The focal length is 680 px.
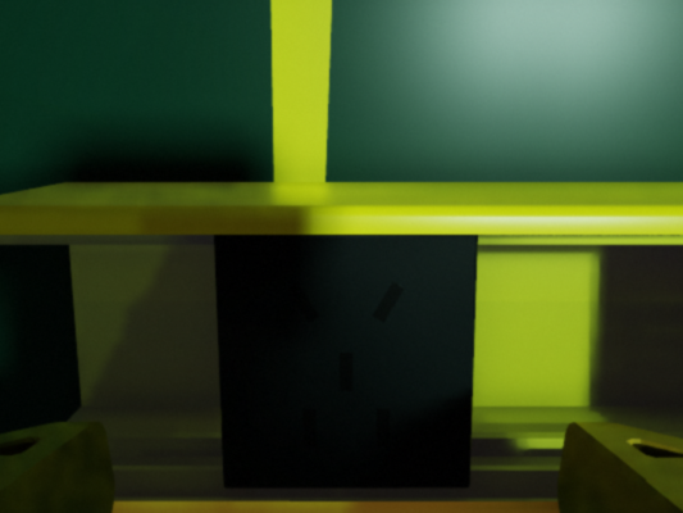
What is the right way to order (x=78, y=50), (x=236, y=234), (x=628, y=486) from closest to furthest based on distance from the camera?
(x=628, y=486) < (x=236, y=234) < (x=78, y=50)

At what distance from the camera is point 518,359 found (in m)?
0.161

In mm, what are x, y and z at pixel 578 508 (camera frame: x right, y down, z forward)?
(30, 32, 86)

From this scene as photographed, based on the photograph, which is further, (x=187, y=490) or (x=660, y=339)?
(x=660, y=339)

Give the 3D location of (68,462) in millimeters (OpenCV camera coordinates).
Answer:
(-32, 24, 81)

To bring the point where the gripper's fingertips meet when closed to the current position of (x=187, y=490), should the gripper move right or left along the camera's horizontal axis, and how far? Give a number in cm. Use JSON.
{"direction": "left", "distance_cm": 2.6}

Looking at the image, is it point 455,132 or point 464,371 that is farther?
point 455,132

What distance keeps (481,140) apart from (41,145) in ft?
0.327

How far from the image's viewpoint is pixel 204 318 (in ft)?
0.526

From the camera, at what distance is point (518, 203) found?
4.37 inches

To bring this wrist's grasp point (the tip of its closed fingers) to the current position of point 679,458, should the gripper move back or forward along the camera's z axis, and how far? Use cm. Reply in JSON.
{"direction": "back", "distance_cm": 1.8}

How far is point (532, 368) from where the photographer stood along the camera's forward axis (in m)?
0.162

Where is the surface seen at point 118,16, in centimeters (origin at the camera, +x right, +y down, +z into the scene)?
(-4.9, -5.3, 15.0)

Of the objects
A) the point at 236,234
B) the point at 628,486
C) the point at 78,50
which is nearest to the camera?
the point at 628,486

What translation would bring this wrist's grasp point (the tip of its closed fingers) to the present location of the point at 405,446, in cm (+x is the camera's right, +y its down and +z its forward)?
(1.2, 0.6, 2.5)

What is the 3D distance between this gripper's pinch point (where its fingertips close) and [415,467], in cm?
3.1

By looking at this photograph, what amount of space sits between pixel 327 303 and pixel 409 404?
2.2 cm

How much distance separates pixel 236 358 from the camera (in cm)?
11.5

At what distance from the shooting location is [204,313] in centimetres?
16.0

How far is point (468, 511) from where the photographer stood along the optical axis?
0.117m

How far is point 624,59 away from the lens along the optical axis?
15.1 centimetres

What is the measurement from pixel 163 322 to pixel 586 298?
9.9 cm

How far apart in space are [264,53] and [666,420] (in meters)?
0.123

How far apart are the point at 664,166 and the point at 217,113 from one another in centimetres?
10.2

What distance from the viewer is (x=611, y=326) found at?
0.524 ft

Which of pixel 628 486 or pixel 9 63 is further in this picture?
pixel 9 63

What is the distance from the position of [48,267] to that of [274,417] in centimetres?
7.7
